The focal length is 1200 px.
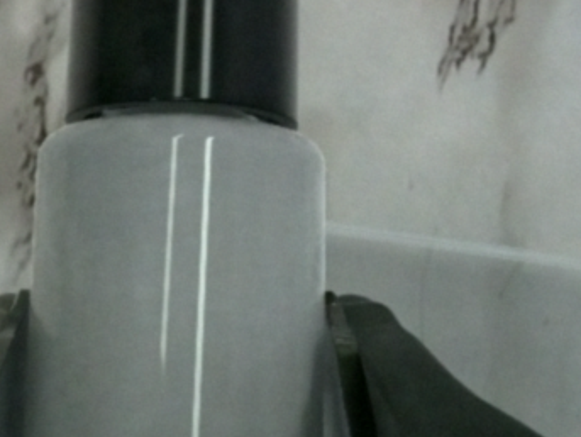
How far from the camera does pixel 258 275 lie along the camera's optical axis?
0.126 m

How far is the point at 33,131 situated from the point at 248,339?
5.30 inches

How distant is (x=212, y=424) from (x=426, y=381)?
0.023 m

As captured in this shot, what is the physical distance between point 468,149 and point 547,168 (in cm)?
2.0

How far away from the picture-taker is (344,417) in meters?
0.124

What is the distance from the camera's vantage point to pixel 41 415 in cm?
12.7

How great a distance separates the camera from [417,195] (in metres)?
0.268

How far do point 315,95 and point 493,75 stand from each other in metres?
0.041

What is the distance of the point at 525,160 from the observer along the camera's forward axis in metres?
0.274

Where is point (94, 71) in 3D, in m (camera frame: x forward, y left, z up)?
(0.132, 0.022, 0.016)

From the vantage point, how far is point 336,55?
261 mm

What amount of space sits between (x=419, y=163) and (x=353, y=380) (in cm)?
14.8

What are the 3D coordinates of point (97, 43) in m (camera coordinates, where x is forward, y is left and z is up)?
(0.132, 0.022, 0.020)

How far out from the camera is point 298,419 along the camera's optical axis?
12.9 cm

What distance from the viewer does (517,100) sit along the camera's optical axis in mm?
272

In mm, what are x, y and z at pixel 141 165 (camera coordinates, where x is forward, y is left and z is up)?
(125, 16, 6)

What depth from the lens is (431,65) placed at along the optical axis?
266 mm
